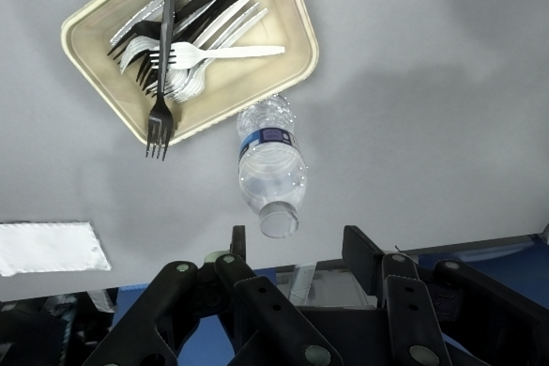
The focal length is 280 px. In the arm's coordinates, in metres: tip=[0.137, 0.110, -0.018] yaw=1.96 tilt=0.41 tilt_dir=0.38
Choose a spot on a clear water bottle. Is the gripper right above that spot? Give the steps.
Clear water bottle: at (283, 171)
Where the gripper would land: (281, 175)
Error right in the image ≈ 0.002 m
Error up in the image ≈ 0.001 m
Image right, in the arm's axes = (cos(yaw), sin(yaw)) = (cos(1.96), sin(1.96)) = (-0.379, 0.925)
Image up, in the arm's axes = (-sin(yaw), cos(yaw)) = (-0.925, -0.379)
Move = error right × image right + error up × image up = 0.002 × (-0.379, 0.925) + 0.001 × (-0.925, -0.379) = (-0.002, 0.001) m
New position = tip + move = (0.137, 0.110) + (-0.002, 0.001) = (0.135, 0.111) m
Distance to move = √((-0.002)² + 0.001²) = 0.002 m
Lined up (within 0.02 m)? 0.002 < 0.02, so yes
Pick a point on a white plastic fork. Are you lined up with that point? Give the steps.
White plastic fork: at (221, 38)
Where the gripper would land: (281, 175)
Error right in the image ≈ -0.053 m
Error up in the image ≈ 0.068 m
Image right, in the arm's axes = (cos(yaw), sin(yaw)) = (cos(1.96), sin(1.96)) = (-0.379, 0.925)
Image up, in the arm's axes = (-sin(yaw), cos(yaw)) = (-0.925, -0.379)
Move = error right × image right + error up × image up = -0.053 × (-0.379, 0.925) + 0.068 × (-0.925, -0.379) = (-0.043, -0.075) m
New position = tip + move = (0.137, 0.110) + (-0.043, -0.075) = (0.094, 0.035) m
Distance to move = √((-0.043)² + (-0.075)²) = 0.086 m
Lined up (within 0.02 m)? 0.086 ≥ 0.02, so no
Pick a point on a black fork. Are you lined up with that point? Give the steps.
Black fork: at (160, 111)
Where the gripper would land: (281, 175)
Error right in the image ≈ -0.124 m
Error up in the image ≈ -0.002 m
Image right, in the arm's axes = (cos(yaw), sin(yaw)) = (cos(1.96), sin(1.96)) = (-0.379, 0.925)
Image up, in the arm's axes = (-sin(yaw), cos(yaw)) = (-0.925, -0.379)
Move = error right × image right + error up × image up = -0.124 × (-0.379, 0.925) + (-0.002) × (-0.925, -0.379) = (0.049, -0.114) m
New position = tip + move = (0.137, 0.110) + (0.049, -0.114) = (0.186, -0.004) m
Distance to move = √(0.049² + (-0.114)²) = 0.124 m
Lined up (within 0.02 m)? 0.124 ≥ 0.02, so no
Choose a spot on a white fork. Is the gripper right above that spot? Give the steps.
White fork: at (186, 60)
Where the gripper would land: (281, 175)
Error right in the image ≈ -0.090 m
Error up in the image ≈ 0.051 m
Image right, in the arm's axes = (cos(yaw), sin(yaw)) = (cos(1.96), sin(1.96)) = (-0.379, 0.925)
Image up, in the arm's axes = (-sin(yaw), cos(yaw)) = (-0.925, -0.379)
Move = error right × image right + error up × image up = -0.090 × (-0.379, 0.925) + 0.051 × (-0.925, -0.379) = (-0.013, -0.103) m
New position = tip + move = (0.137, 0.110) + (-0.013, -0.103) = (0.124, 0.007) m
Distance to move = √((-0.013)² + (-0.103)²) = 0.104 m
Lined up (within 0.02 m)? 0.104 ≥ 0.02, so no
